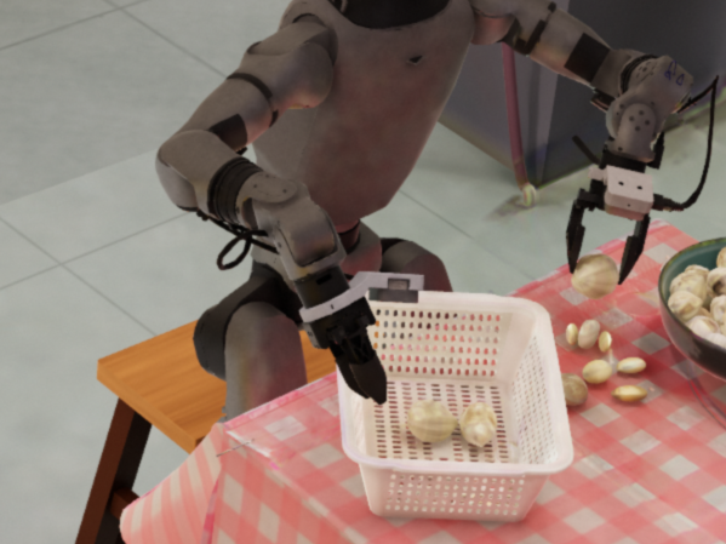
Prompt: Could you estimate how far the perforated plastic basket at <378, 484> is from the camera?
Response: About 285 cm

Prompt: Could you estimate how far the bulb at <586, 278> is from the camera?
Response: About 301 cm

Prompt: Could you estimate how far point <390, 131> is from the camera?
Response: About 313 cm

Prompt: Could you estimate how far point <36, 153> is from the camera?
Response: About 479 cm

